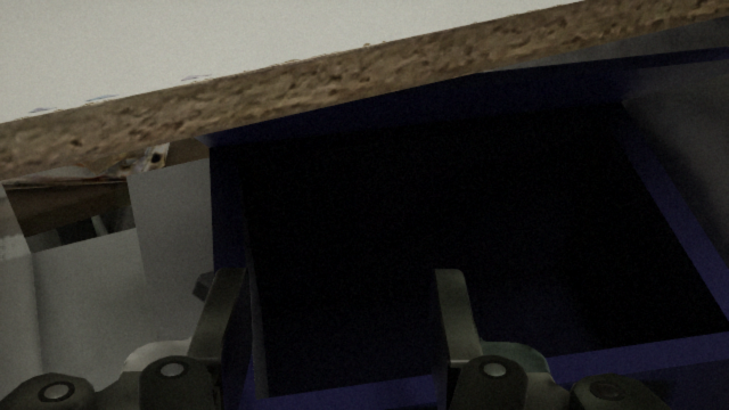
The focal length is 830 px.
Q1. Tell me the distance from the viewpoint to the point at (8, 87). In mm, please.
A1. 154 millimeters

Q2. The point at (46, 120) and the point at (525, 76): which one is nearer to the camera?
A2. the point at (46, 120)

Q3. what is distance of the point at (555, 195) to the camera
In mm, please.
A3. 379 millimeters

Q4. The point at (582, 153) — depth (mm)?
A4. 364 millimeters

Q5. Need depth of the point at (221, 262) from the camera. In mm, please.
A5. 293 millimeters

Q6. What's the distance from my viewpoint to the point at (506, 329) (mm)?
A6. 391 millimeters

